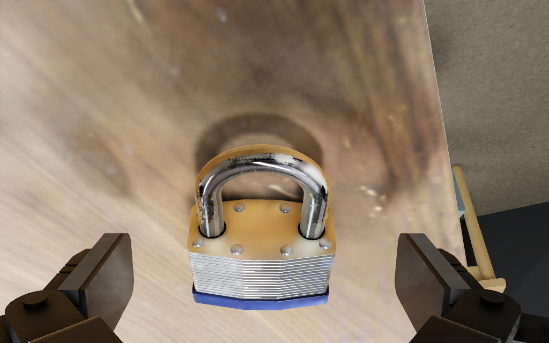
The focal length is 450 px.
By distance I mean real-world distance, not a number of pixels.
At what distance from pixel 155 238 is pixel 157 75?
0.279ft

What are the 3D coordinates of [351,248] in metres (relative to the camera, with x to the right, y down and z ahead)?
(0.033, 0.033, 0.191)

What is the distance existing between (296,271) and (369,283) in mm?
77

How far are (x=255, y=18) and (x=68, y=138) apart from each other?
0.232 feet

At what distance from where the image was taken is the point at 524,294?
60.01 inches

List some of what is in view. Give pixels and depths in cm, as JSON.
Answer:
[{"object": "metal padlock", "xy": [250, 252], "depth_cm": 14.7}]

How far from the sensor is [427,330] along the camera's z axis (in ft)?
0.27

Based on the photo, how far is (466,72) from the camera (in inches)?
47.58

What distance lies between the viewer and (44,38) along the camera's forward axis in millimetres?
110

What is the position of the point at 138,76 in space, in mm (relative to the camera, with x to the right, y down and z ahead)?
(-36, -25, 119)

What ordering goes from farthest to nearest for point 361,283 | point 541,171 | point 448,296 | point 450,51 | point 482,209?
point 482,209, point 541,171, point 450,51, point 361,283, point 448,296

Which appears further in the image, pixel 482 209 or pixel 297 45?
pixel 482 209

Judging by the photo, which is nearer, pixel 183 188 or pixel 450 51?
pixel 183 188

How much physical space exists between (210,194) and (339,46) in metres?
0.06

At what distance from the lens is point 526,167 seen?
4.991 ft

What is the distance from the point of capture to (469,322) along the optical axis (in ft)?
0.31

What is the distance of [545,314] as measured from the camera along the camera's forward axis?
4.806ft

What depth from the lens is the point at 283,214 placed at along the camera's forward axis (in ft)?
0.52
